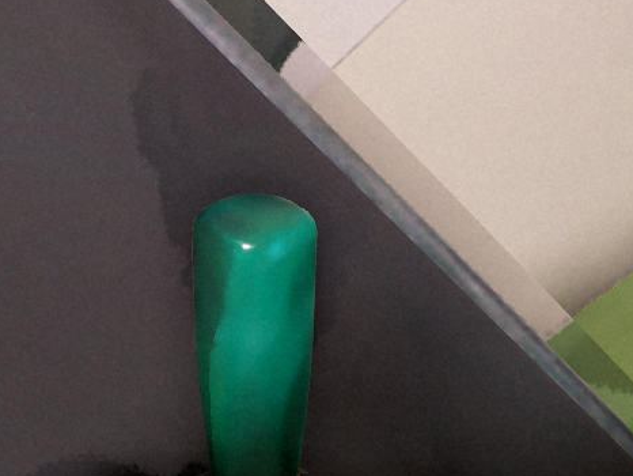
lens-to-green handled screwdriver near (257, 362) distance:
138 mm
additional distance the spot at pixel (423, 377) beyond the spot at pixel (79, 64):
32 mm
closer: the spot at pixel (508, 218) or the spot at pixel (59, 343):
The spot at pixel (59, 343)
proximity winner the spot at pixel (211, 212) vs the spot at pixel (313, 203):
The spot at pixel (211, 212)
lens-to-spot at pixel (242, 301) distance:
133 mm
